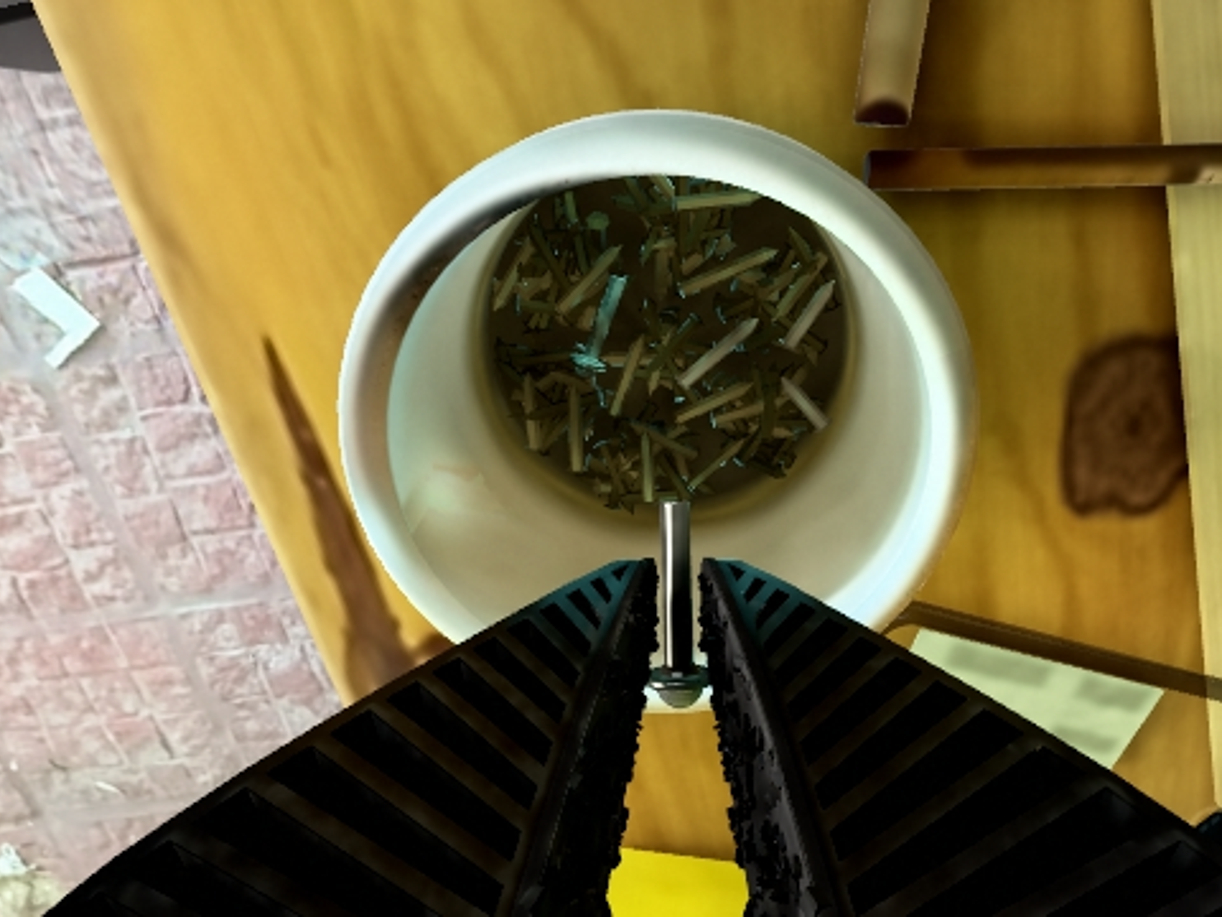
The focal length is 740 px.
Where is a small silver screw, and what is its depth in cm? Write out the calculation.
Location: (673, 518)
Opposite edges: (678, 502), (678, 707)
Size in the image = 707 - 502 = 205 px
True size ≈ 2.2 cm
Depth = focal length × true size / size in the image = 740 × 2.2 / 205 = 7.9 cm
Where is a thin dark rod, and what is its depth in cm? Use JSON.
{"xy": [948, 166], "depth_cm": 15.9}
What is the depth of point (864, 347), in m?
0.159
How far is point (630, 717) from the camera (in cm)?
6.9
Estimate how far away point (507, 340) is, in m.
0.181
